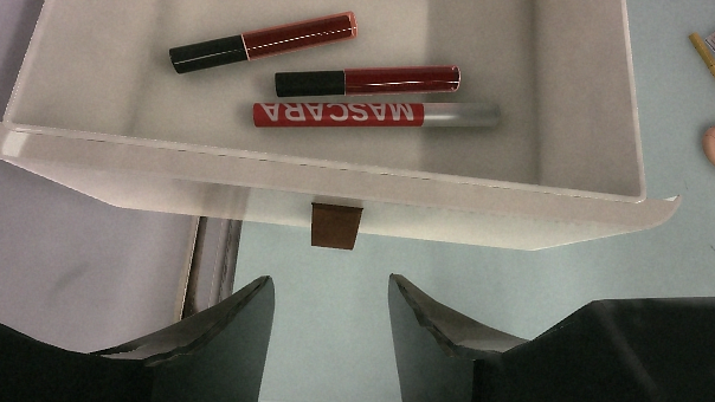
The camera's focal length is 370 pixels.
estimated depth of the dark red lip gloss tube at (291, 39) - 20.7 cm
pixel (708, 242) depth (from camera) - 40.0 cm
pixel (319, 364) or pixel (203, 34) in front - pixel (203, 34)
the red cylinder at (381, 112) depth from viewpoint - 20.2 cm
